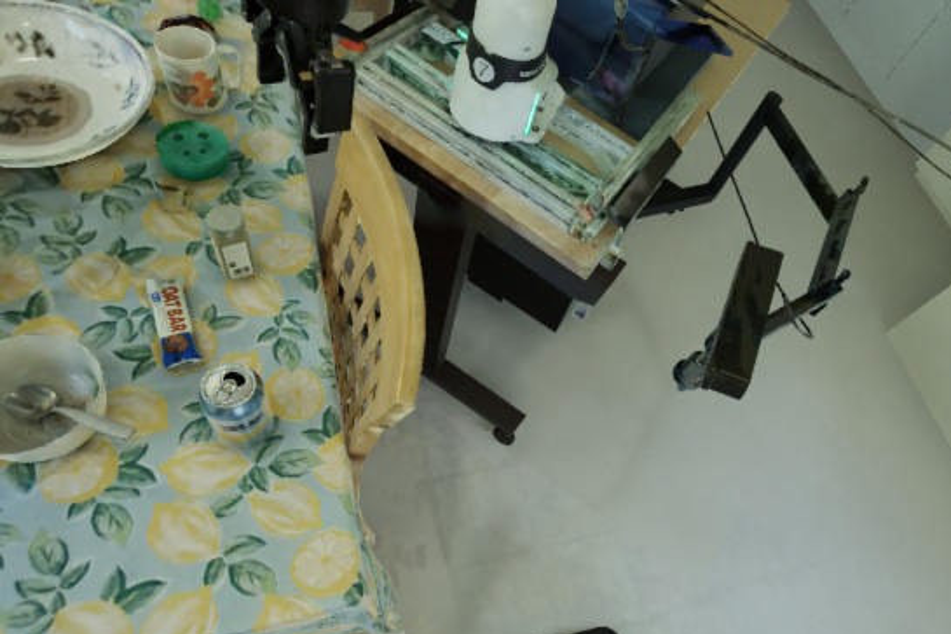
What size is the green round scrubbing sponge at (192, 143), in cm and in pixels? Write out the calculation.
Physical size: about 9.6 cm
Opposite edges: (192, 120), (192, 181)
Size in the image = 181 - 120 = 61 px
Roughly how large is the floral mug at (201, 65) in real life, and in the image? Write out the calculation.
Physical size: about 11.6 cm
Opposite edges: (164, 78), (239, 54)
Size in the image = sqrt((239 - 164)^2 + (78 - 54)^2) = 79 px
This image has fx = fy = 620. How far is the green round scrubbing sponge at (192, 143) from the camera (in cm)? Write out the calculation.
Distance = focal length * physical size / size in the image = 620 * 9.6 / 61 = 97.6 cm
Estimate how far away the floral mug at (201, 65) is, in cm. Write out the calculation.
Distance = focal length * physical size / size in the image = 620 * 11.6 / 79 = 91.0 cm
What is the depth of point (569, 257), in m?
1.002
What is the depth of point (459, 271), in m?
1.255
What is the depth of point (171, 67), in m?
0.921
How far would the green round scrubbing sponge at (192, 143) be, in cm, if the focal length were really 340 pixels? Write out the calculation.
Distance = focal length * physical size / size in the image = 340 * 9.6 / 61 = 53.5 cm
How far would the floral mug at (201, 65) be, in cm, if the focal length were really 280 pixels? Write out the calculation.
Distance = focal length * physical size / size in the image = 280 * 11.6 / 79 = 41.1 cm
